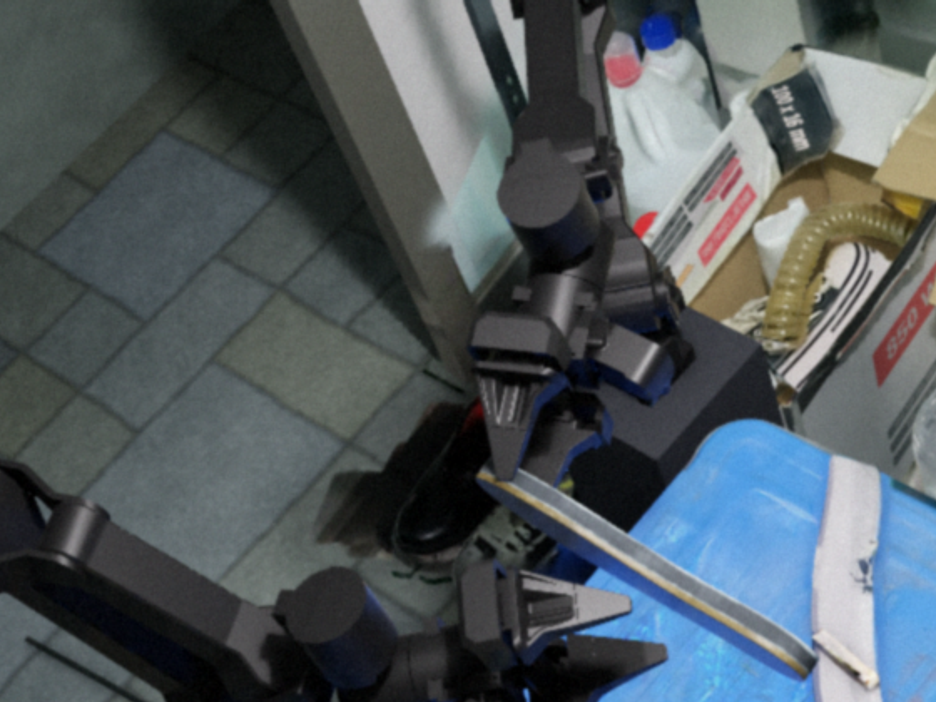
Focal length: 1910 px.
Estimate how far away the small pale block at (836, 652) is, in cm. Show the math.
Physical size ~ 5.7 cm
Edges: (815, 634), (874, 685)
Size in the image = sqrt((874 - 815)**2 + (685 - 634)**2) = 78 px
Distance = focal length * physical size / size in the image = 1910 * 5.7 / 78 = 139.6 cm
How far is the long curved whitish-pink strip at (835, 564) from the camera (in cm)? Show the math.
Physical size ~ 4.4 cm
Edges: (814, 564), (873, 566)
Size in the image = sqrt((873 - 814)**2 + (566 - 564)**2) = 59 px
Distance = focal length * physical size / size in the image = 1910 * 4.4 / 59 = 142.4 cm
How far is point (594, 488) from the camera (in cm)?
172.8
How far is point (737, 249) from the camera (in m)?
2.108
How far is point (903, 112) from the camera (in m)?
2.008
